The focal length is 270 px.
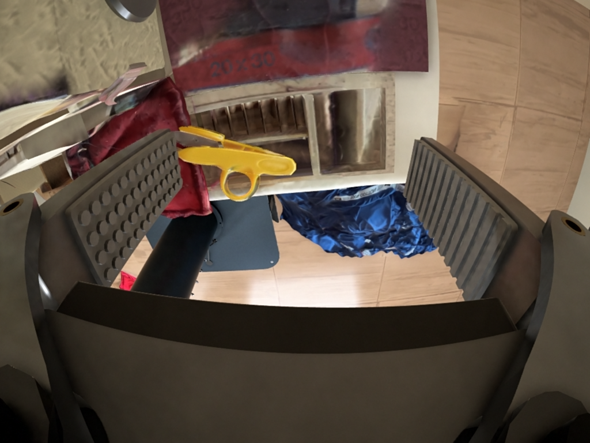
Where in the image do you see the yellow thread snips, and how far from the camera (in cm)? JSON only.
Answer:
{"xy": [255, 160], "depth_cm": 22.5}

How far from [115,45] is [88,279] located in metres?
0.15

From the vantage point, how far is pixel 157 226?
0.95m

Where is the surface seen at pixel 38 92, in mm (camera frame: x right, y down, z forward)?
(-115, -58, 72)

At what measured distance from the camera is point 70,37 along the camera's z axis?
79mm

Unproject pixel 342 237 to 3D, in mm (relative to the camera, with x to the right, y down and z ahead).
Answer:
(210, 73, 1185)

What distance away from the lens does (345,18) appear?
0.16 m

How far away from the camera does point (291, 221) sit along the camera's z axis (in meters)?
1.20

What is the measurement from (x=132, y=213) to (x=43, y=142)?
18.3cm

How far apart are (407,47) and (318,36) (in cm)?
6.8

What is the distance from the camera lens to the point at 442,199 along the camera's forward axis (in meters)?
0.07

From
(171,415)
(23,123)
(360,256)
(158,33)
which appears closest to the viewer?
(171,415)

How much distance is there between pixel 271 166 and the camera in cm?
23.0

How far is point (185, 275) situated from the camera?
651mm

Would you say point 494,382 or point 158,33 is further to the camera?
point 158,33

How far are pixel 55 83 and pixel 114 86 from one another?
0.107 ft

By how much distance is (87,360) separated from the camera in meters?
0.02

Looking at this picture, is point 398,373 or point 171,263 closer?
point 398,373
